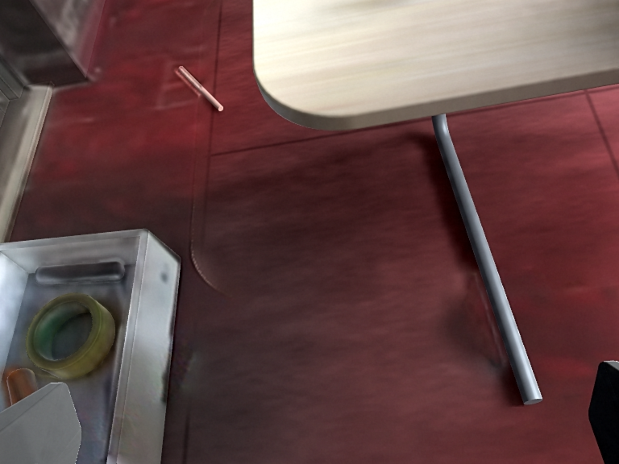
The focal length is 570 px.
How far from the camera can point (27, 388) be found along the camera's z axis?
758 mm

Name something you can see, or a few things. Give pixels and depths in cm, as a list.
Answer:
- yellow-green tape roll (56,315): 81.7 cm

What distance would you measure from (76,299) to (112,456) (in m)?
0.248

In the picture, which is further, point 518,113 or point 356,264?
point 518,113

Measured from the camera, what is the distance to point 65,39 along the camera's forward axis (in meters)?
1.092

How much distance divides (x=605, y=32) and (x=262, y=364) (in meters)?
0.570

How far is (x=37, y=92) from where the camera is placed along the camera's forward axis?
3.722ft

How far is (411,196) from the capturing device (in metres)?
0.837

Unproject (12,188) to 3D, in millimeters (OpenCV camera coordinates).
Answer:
(-521, -77, 1007)

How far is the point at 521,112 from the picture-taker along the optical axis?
874 mm

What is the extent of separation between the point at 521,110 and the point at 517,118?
17mm

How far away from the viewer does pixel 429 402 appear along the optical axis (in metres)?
0.681

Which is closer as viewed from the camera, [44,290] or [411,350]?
[411,350]

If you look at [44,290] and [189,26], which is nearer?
[44,290]

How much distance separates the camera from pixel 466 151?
0.858m

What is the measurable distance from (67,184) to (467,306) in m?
0.702

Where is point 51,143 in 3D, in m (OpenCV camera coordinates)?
(-0.479, -0.164, 1.064)

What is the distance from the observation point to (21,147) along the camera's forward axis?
1058mm
